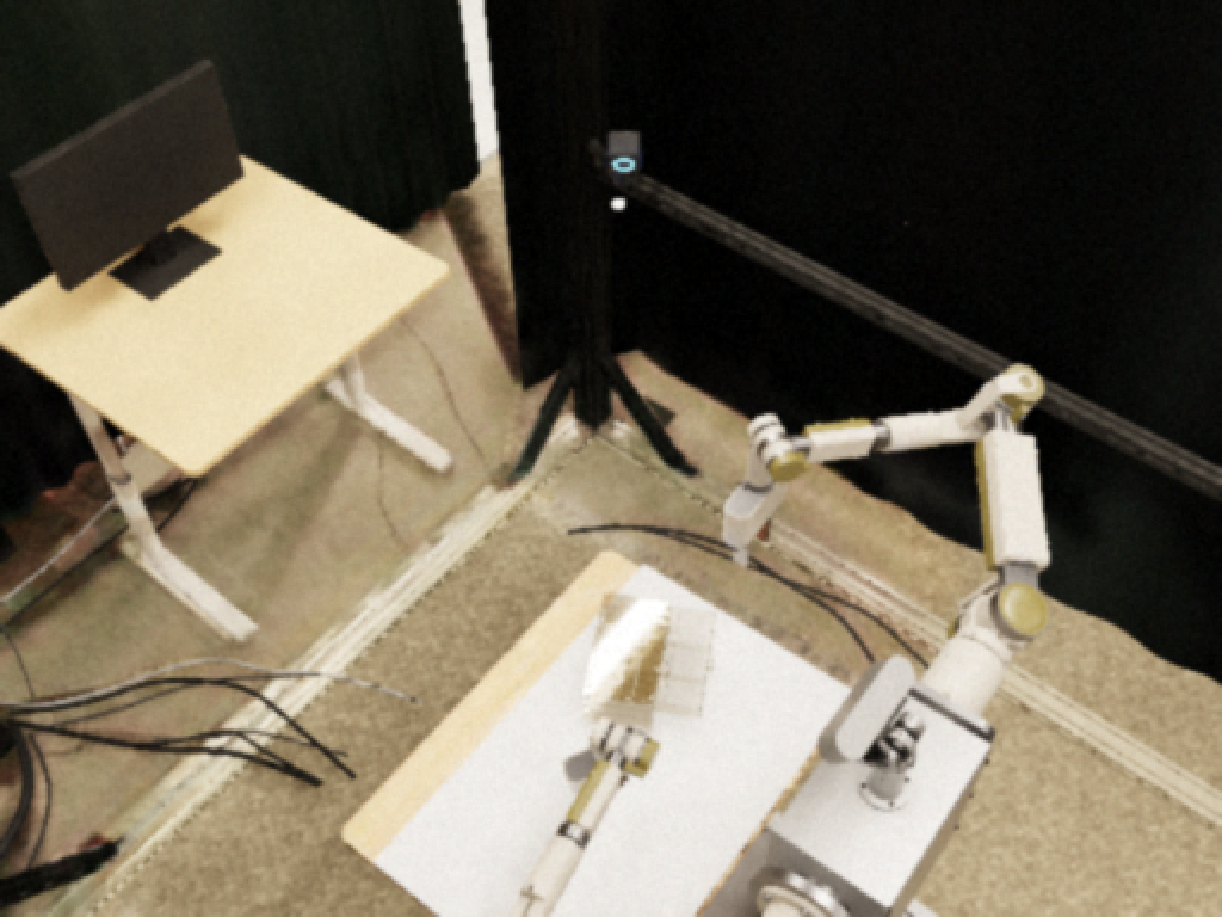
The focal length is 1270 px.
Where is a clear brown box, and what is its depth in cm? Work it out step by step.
Location: (669, 660)
Edge pixels: (589, 656), (706, 673)
Size in the image = sqrt((706 - 589)**2 + (673 - 656)**2) = 118 px
Real size ~ 22.1 cm
Distance = focal length * real size / size in the image = 1270 * 22.1 / 118 = 237.9 cm
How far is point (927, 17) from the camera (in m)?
2.496
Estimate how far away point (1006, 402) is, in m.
1.928
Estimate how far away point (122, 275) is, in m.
3.000
